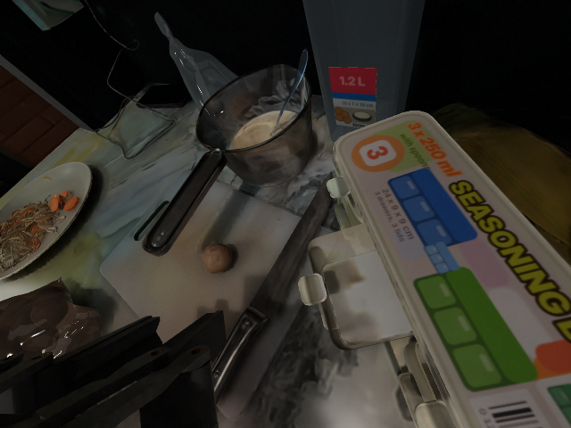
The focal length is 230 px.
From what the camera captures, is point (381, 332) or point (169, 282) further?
point (169, 282)

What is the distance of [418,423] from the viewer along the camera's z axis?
11.3 cm

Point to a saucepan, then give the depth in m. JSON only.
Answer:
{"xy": [278, 157], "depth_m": 0.266}

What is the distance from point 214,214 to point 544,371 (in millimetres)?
314

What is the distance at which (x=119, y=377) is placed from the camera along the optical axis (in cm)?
8.3

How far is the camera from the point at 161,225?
0.23 metres

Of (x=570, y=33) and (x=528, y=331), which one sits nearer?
(x=528, y=331)

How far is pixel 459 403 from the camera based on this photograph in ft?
0.35

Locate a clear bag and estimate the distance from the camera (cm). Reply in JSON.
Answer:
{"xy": [202, 76], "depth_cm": 37.3}

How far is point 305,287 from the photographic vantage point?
161 mm

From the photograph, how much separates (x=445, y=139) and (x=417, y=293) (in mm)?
121

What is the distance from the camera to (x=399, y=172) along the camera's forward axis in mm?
174

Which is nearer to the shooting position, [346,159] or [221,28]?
[346,159]

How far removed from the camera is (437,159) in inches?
6.71

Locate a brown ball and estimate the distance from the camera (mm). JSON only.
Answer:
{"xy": [211, 258], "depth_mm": 252}

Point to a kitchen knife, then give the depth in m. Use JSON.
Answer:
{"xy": [248, 325], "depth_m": 0.220}

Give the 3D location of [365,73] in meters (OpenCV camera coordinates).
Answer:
(0.078, -0.137, 0.225)

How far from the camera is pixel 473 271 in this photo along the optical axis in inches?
5.09

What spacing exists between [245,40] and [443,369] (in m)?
0.47

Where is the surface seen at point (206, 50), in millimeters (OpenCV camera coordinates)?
(-151, -313, 442)

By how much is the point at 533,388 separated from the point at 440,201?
0.10m
